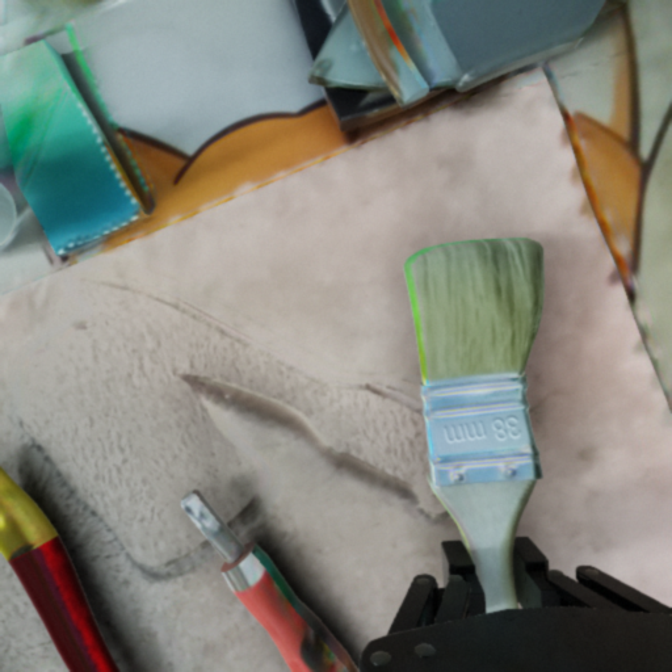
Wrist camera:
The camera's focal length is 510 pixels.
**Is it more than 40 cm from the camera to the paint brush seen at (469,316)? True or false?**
False.

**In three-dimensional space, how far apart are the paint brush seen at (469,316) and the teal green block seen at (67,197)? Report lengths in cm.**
15.8

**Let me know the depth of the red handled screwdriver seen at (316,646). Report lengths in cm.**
18.8

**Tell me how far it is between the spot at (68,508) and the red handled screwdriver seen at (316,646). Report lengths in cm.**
11.0

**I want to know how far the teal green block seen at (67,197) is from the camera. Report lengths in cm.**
19.9

